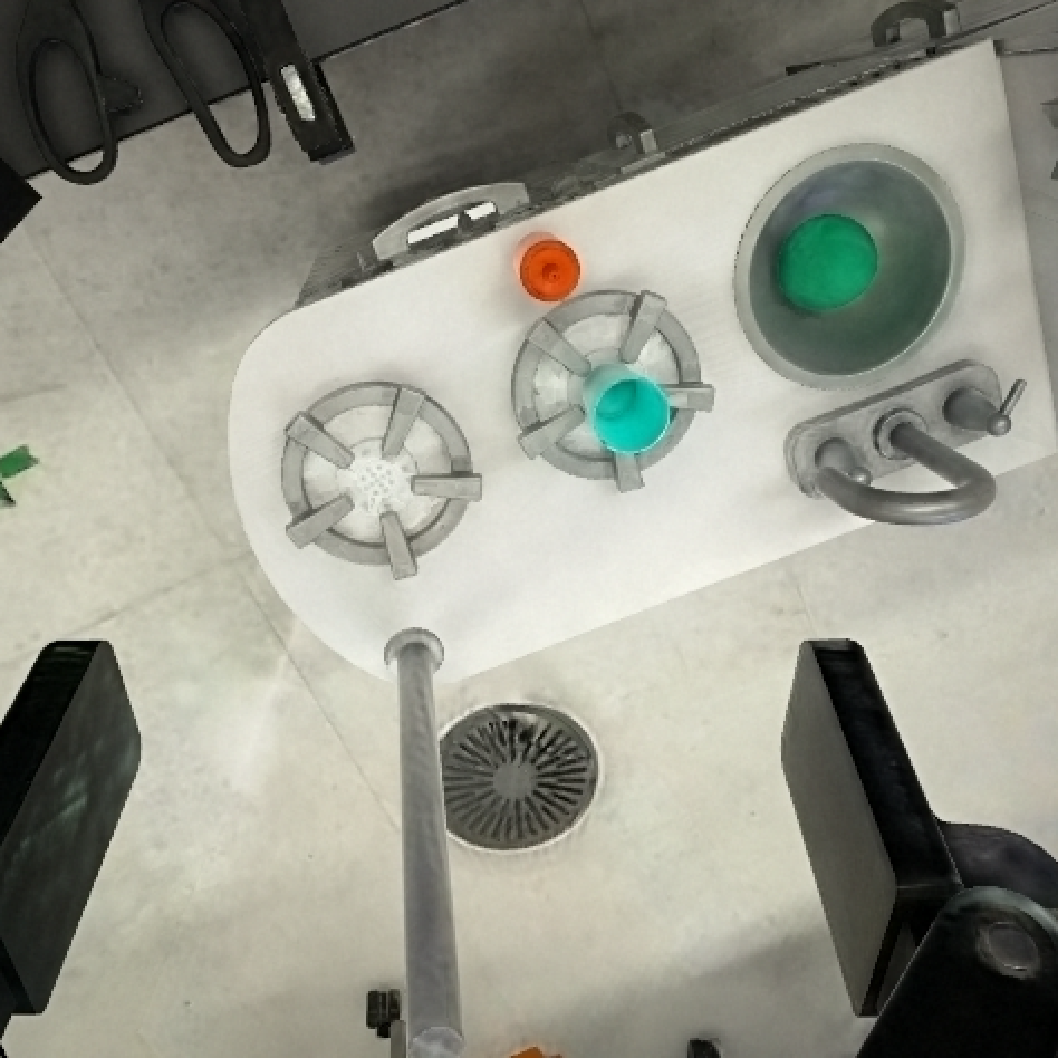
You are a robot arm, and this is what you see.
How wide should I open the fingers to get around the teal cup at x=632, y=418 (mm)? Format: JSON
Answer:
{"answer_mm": 48}
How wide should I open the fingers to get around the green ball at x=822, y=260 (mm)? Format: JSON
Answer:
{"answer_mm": 67}
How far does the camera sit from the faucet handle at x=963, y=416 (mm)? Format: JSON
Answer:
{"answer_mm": 720}
